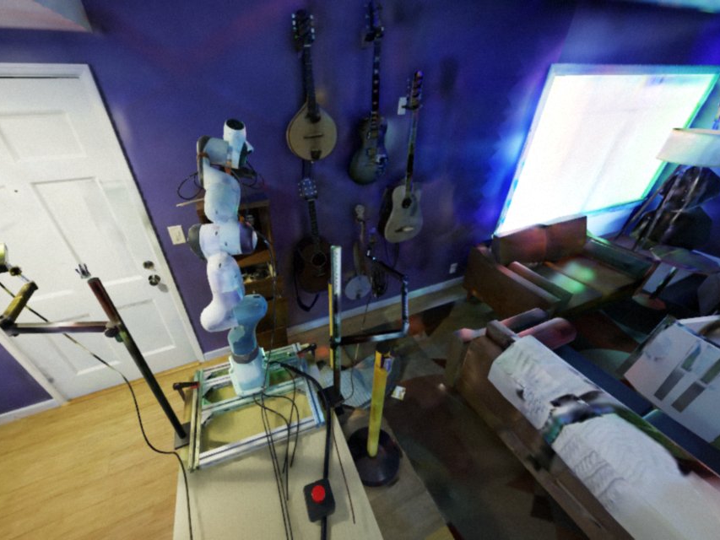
The distance between the lens and the banjo at (358, 289) is 2.61 m.
Of pixel (246, 65) and the barrier post at (381, 460), nearest the camera position is pixel (246, 65).
The mandolin at (316, 137) sits 1.74 m from the camera.
Of the electric guitar at (368, 129) and the acoustic guitar at (315, 262), the one farther from the camera is the acoustic guitar.
Between pixel (382, 258) and pixel (148, 305), the one lying at greater depth is pixel (382, 258).
The estimated depth of pixel (81, 341) from the camera is 1.76 m.
